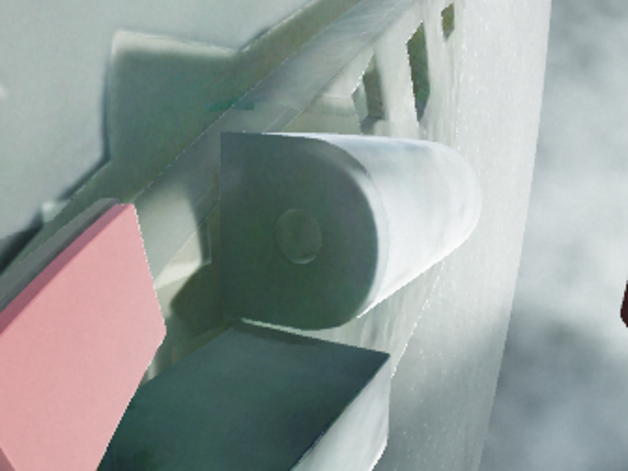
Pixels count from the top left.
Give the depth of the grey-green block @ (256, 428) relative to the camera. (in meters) The grey-green block @ (256, 428) sits about 0.327 m away.
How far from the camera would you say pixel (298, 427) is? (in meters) Roughly 0.327 m from the viewpoint.
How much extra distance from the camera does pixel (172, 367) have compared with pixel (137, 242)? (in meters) Looks like 0.337 m.
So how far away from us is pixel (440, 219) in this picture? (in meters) Approximately 0.484 m.
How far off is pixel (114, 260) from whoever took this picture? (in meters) I'd estimate 0.068 m.
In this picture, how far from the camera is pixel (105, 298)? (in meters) It's about 0.065 m away.
